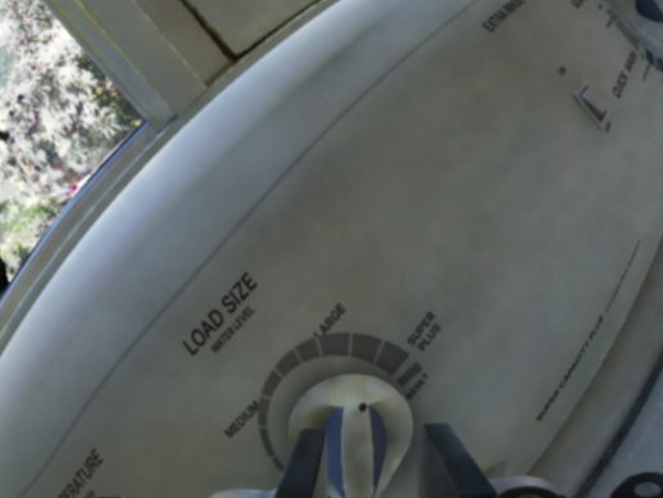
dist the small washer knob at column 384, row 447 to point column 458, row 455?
0.044 m
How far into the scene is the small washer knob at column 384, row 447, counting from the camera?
0.103 m
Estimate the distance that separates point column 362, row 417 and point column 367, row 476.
0.017 m
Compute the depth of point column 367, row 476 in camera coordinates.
0.090 m
